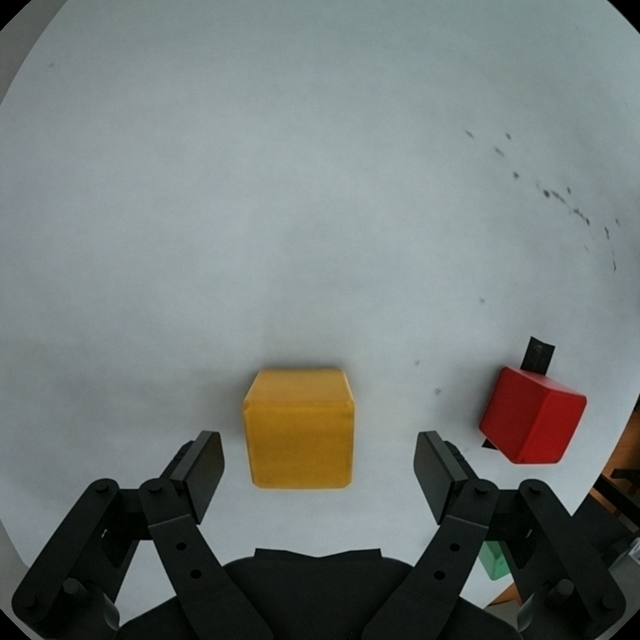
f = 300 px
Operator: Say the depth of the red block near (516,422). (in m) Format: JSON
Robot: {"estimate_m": 0.137}
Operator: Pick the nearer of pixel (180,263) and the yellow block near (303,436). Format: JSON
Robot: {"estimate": "yellow block near (303,436)"}
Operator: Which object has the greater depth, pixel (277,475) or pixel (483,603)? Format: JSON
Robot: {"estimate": "pixel (483,603)"}
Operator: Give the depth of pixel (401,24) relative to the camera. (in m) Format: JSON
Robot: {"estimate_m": 0.129}
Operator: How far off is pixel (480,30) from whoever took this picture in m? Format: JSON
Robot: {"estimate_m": 0.128}
